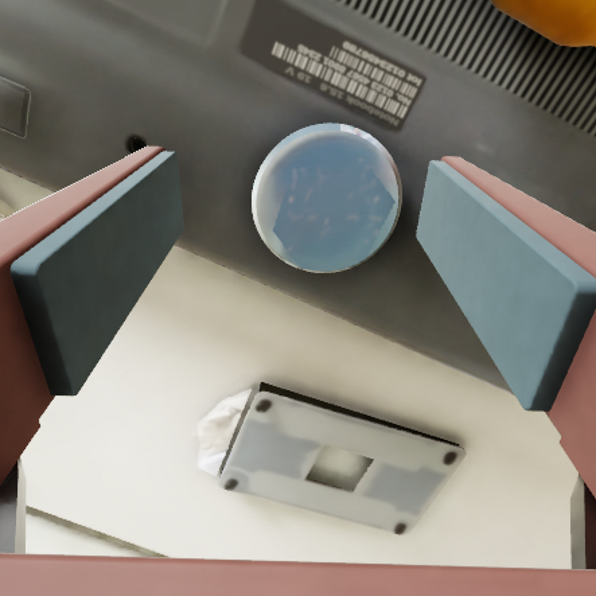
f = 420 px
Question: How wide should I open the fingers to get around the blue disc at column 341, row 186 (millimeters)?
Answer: roughly 43 mm

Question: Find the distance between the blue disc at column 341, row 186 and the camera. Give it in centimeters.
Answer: About 11.7 cm from the camera.

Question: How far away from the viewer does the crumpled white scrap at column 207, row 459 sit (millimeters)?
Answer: I'd estimate 205 mm.

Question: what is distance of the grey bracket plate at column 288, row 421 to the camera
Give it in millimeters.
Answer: Roughly 190 mm.

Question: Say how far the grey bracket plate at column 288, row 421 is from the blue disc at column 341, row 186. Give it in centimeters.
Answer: It comes to 11.7 cm.

